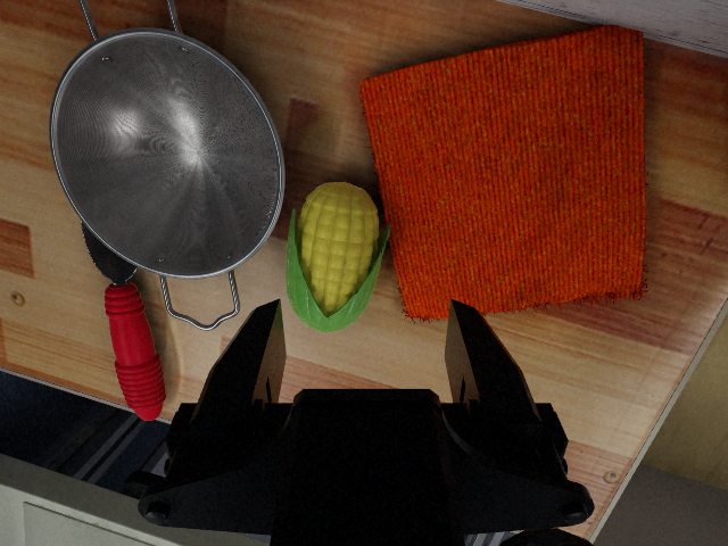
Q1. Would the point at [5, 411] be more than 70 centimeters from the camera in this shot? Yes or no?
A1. No

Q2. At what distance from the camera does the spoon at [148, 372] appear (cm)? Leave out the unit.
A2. 26.0

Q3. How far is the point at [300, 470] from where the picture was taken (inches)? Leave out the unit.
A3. 3.1

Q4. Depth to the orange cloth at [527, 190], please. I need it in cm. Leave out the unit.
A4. 19.9

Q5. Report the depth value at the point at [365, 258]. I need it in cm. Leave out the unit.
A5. 20.3

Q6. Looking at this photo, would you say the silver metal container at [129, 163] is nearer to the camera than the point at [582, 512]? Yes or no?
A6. No

